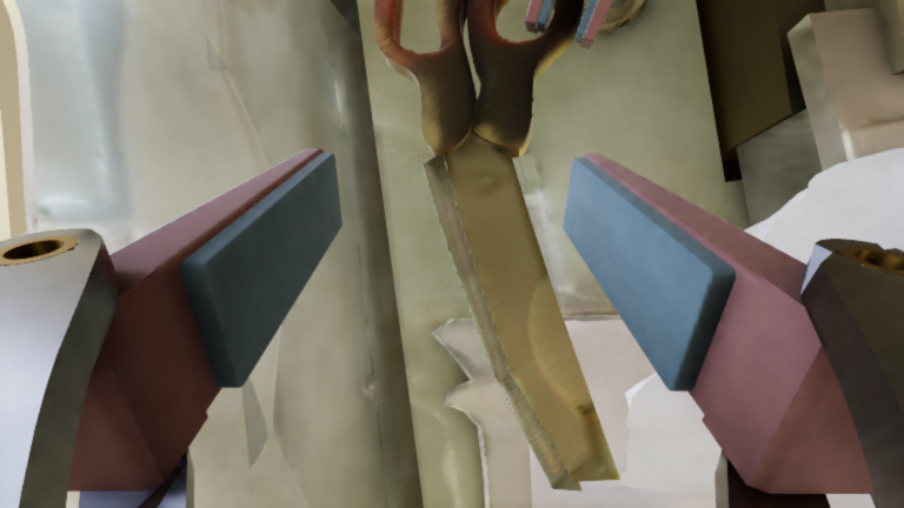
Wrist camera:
If the gripper were to line up with pixel 833,235, would it shift left or right? Answer in JSON.
=> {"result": "right"}
How much reach is still needed along the approach axis to get level with pixel 842,54? Report lengths in inches. Round it. Answer in JSON.
=> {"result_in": 3}
Along the tool's pointing axis, how far past the tip is pixel 811,125? Report lengths in inches. Round it. Answer in JSON.
=> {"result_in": 3}
Tell me the distance from the viewpoint to pixel 833,235. Report lengths in inches. Round it. Answer in JSON.
=> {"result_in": 5}
Move the end effector until it points at pixel 811,125 — how far in each direction, sideways and vertical? Report lengths in inches. Round it. Answer in JSON. Count right and up as positive.
=> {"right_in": 6, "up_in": 0}
